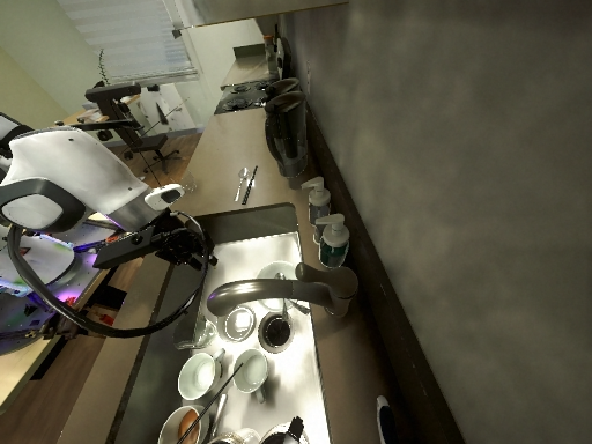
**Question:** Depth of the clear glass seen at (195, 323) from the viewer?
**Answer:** Close to 53.0 centimeters.

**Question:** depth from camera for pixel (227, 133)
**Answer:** Its depth is about 104.5 centimeters.

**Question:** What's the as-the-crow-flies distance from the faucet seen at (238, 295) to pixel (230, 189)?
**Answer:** It's about 54.5 centimeters.

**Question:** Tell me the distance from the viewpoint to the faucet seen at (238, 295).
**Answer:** About 26.2 centimeters from the camera.

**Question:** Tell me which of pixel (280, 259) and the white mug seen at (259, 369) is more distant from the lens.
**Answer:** Pixel (280, 259) is the more distant one.

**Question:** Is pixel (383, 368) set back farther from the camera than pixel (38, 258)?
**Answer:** Nope

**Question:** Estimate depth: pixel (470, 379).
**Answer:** Maybe 19.0 centimeters.

